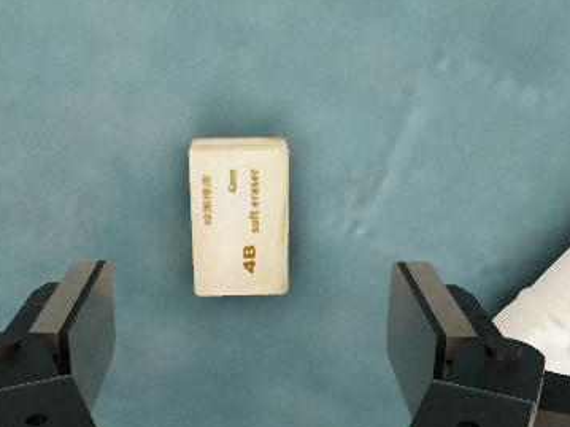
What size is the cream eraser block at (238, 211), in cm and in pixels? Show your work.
Physical span ≈ 4.4 cm
Endpoints: (238, 138), (238, 295)
Apparent span = 295 − 138 = 157 px
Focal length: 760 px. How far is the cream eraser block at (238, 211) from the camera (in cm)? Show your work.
Depth = focal length × physical span / apparent span = 760 × 4.4 / 157 = 21.3 cm
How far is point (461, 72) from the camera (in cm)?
20.6
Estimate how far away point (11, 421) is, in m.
0.087
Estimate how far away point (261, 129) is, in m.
0.213
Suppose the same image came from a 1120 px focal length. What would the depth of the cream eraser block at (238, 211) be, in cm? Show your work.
Depth = focal length × physical span / apparent span = 1120 × 4.4 / 157 = 31.4 cm
